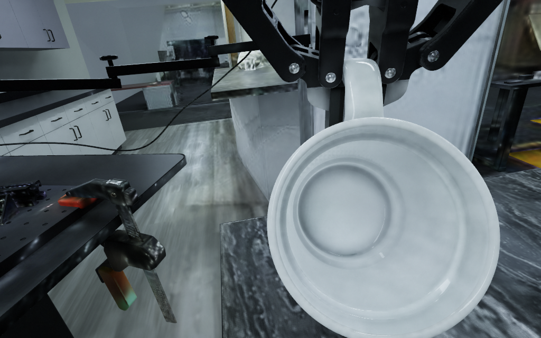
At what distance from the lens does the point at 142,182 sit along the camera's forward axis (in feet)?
1.353

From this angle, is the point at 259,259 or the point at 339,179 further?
the point at 259,259

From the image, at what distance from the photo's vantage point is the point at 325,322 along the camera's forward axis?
0.106 metres

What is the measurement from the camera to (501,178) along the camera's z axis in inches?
13.95

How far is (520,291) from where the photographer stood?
0.204m

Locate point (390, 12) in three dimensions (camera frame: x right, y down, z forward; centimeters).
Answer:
(5.0, -6.5, 11.4)

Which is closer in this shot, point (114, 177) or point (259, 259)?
point (259, 259)

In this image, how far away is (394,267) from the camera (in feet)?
0.511

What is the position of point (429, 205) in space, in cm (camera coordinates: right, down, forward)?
(8.2, 1.9, 14.2)

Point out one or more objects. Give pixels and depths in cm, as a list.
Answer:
- white mug (406, 244): 16.3 cm

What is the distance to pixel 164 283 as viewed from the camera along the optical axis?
153.0 cm

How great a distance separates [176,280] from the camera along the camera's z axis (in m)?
1.540

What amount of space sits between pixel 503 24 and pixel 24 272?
70.70 inches

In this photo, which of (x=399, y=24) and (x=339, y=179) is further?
(x=339, y=179)

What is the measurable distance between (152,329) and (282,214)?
1.474 metres

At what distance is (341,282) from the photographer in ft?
0.493

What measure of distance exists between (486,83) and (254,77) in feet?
4.114

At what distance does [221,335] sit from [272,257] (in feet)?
4.385
